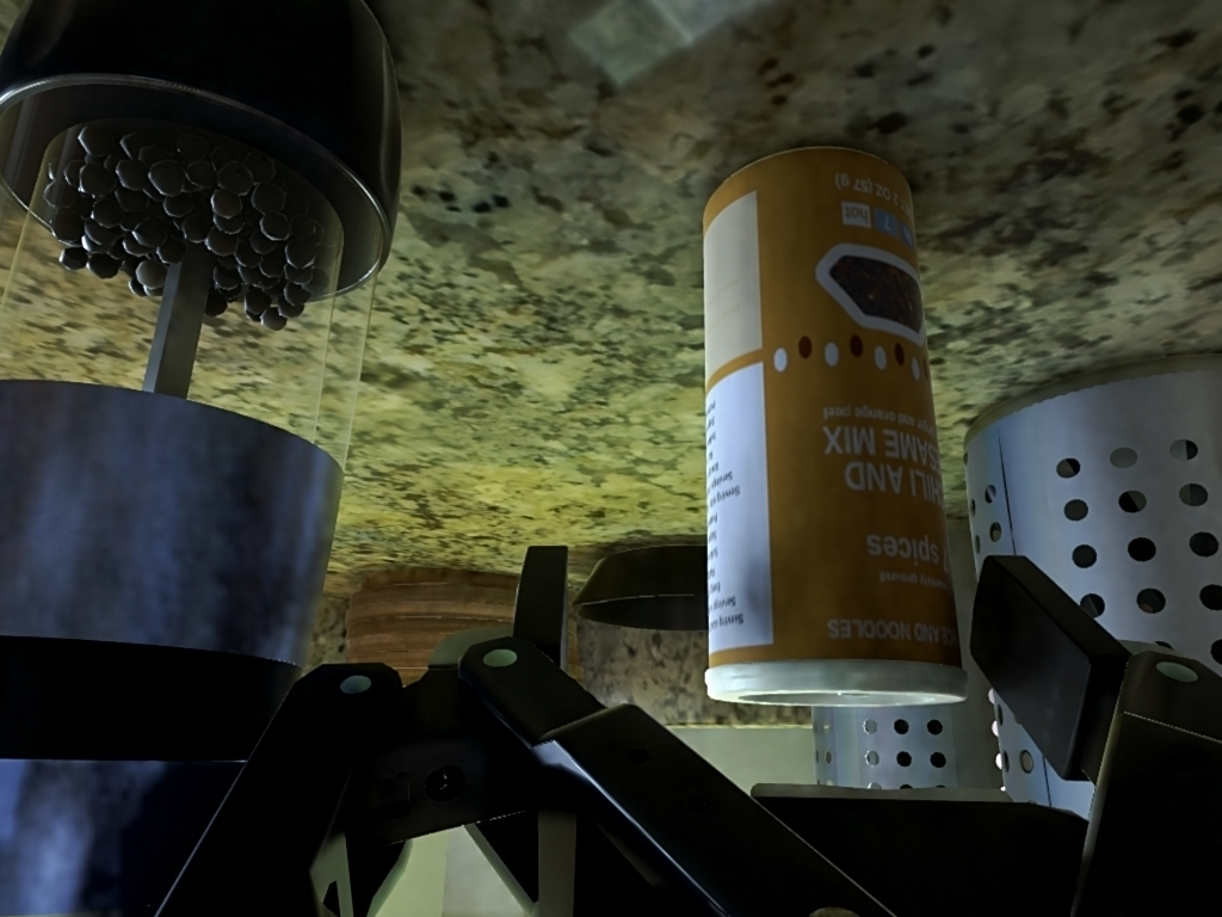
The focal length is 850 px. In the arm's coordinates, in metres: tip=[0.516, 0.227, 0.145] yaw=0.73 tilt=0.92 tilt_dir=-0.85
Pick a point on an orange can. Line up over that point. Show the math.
Orange can: pixel (779, 352)
Going straight down, the gripper lands at: (750, 209)
Error right in the picture ≈ 0.000 m
Error up in the picture ≈ 0.021 m, after correcting for the viewing angle (in raw pixels, the point is below the landing spot)
Picture right, in the arm's axes = (cos(yaw), sin(yaw)) = (cos(0.73), sin(0.73)) = (0.745, 0.667)
Picture up, in the arm's axes = (-sin(yaw), cos(yaw)) = (-0.667, 0.745)
Move = error right × picture right + error up × picture up = 0.000 × (0.745, 0.667) + 0.021 × (-0.667, 0.745) = (-0.014, 0.016) m
New position = tip + move = (0.516, 0.227) + (-0.014, 0.016) = (0.502, 0.243) m
Length of the move = √((-0.014)² + 0.016²) = 0.021 m
Lined up before moving (within 0.02 m)? 0.021 ≥ 0.02, so no
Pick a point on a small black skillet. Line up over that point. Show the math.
Small black skillet: pixel (610, 592)
Going straight down, the gripper lands at: (750, 209)
Error right in the picture ≈ -0.026 m
Error up in the picture ≈ -0.341 m
Picture right, in the arm's axes = (cos(yaw), sin(yaw)) = (cos(0.73), sin(0.73)) = (0.745, 0.667)
Picture up, in the arm's axes = (-sin(yaw), cos(yaw)) = (-0.667, 0.745)
Move = error right × picture right + error up × picture up = -0.026 × (0.745, 0.667) + (-0.341) × (-0.667, 0.745) = (0.208, -0.271) m
New position = tip + move = (0.516, 0.227) + (0.208, -0.271) = (0.724, -0.044) m
Length of the move = √(0.208² + (-0.271)²) = 0.342 m
Lined up before moving (within 0.02 m)? 0.342 ≥ 0.02, so no
